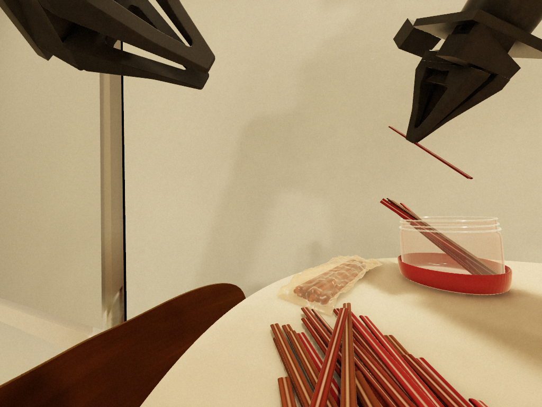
Query: Camera-to-clear container located at 423,259 range? In inches, please.
Result: 7.8 inches
Query: Camera-to-point 221,286 range? In inches, please.
Result: 16.9 inches
Query: Camera-to-point 496,36 range? In inches, please.
Result: 6.0 inches
Query: Camera-to-point 339,368 range? In inches, please.
Result: 3.8 inches
Query: Camera-to-point 141,41 range? In inches, please.
Result: 4.4 inches
Query: Camera-to-point 290,397 range? In inches, please.
Result: 3.3 inches
Query: Depth of point 306,310 from the viewer? In inches, please.
Result: 6.0 inches
Query: Estimate the distance from the camera to point 417,53. In inches, please.
Result: 9.8 inches
